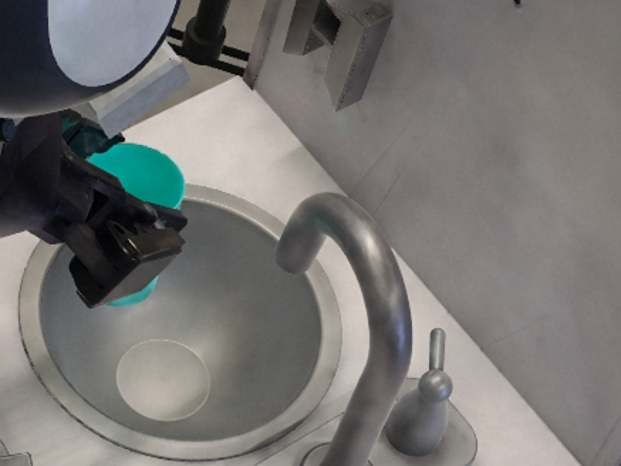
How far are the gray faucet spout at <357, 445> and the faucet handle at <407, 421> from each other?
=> 53 mm.
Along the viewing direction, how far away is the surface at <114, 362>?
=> 1162 mm.
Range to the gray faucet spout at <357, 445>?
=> 1014 mm.
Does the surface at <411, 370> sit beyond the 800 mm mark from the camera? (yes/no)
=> Yes.
